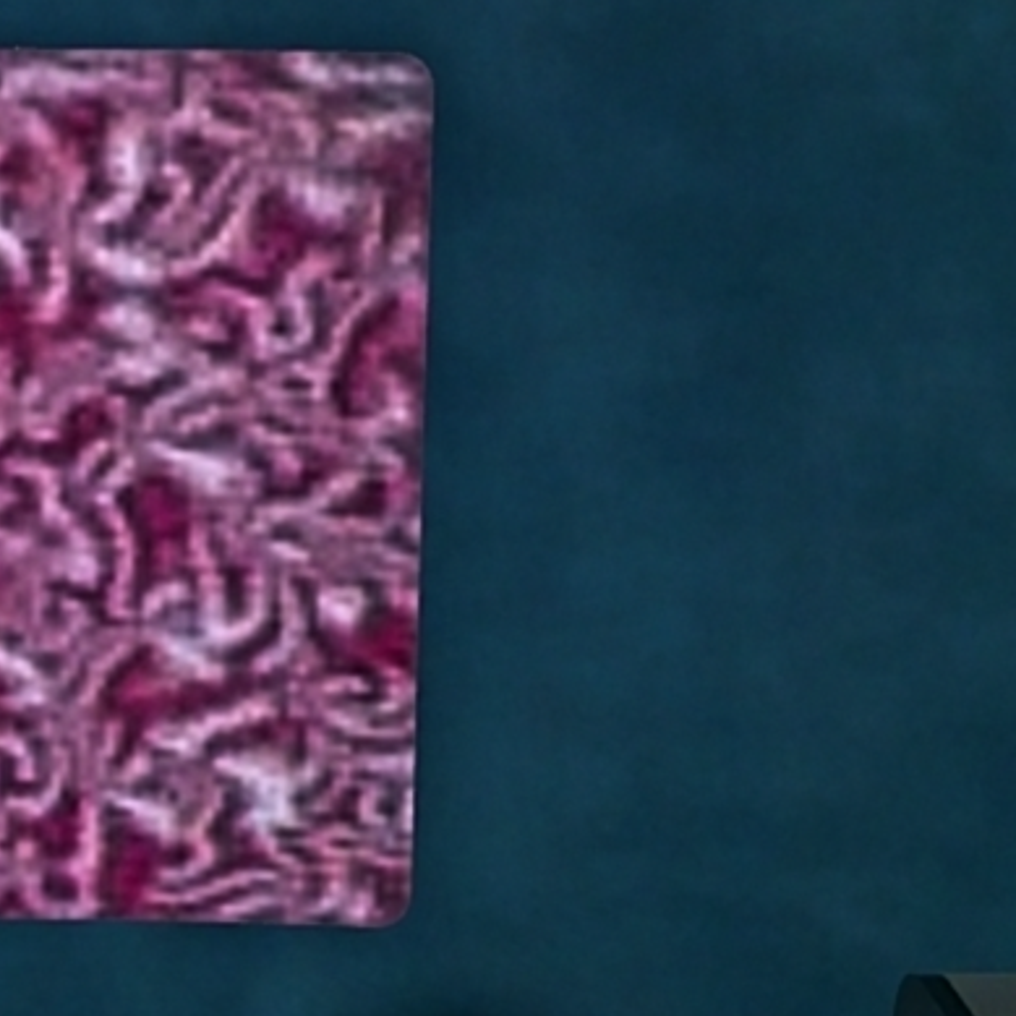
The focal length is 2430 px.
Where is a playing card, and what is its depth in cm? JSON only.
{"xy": [142, 460], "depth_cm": 23.9}
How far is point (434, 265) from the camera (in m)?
0.235
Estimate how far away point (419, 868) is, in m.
0.248
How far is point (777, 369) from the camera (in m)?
0.236
